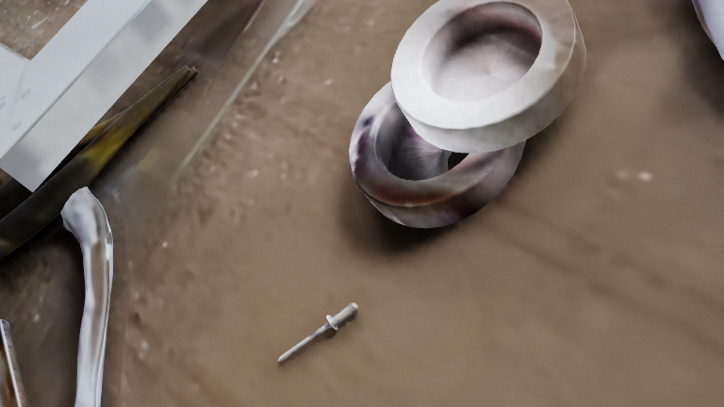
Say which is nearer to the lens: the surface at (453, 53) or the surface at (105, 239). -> surface at (453, 53)
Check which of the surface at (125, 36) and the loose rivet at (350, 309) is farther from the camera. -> surface at (125, 36)
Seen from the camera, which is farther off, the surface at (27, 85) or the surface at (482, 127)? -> surface at (27, 85)
